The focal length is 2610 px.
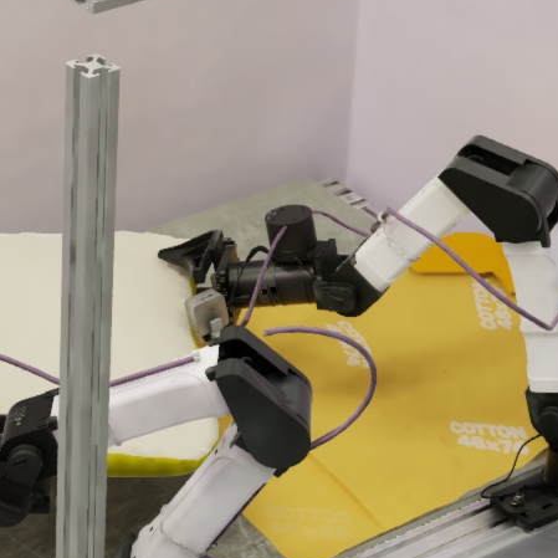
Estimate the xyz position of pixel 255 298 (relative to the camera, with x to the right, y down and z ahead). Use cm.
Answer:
(-2.7, 2.3, 301.6)

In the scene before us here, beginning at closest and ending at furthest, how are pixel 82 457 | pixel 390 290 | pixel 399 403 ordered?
pixel 82 457
pixel 399 403
pixel 390 290

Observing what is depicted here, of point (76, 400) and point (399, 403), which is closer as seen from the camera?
point (76, 400)

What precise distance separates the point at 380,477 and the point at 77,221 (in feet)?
3.830

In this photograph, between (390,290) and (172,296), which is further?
(390,290)

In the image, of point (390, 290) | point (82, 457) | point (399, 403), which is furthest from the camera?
point (390, 290)

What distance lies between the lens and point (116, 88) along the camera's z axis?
6.397ft

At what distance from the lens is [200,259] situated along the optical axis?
3119mm

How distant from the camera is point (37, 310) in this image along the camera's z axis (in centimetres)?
300.8

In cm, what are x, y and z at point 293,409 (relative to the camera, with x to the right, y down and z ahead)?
(1.5, 12.8, 255.5)

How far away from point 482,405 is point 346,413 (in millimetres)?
174

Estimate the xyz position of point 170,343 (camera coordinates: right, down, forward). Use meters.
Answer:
(-0.124, 0.074, 3.005)

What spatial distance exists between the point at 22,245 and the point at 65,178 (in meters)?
1.191

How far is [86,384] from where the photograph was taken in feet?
6.795

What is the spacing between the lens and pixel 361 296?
3057mm

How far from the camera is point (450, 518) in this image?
3044 mm

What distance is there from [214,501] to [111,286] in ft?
2.039

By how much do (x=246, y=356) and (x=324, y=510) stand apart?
0.490m

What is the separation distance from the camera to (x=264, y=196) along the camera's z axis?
12.046 ft

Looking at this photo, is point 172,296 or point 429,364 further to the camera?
point 429,364

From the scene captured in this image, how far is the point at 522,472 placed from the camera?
3134 millimetres

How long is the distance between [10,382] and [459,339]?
2.392 feet

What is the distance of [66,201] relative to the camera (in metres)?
2.002
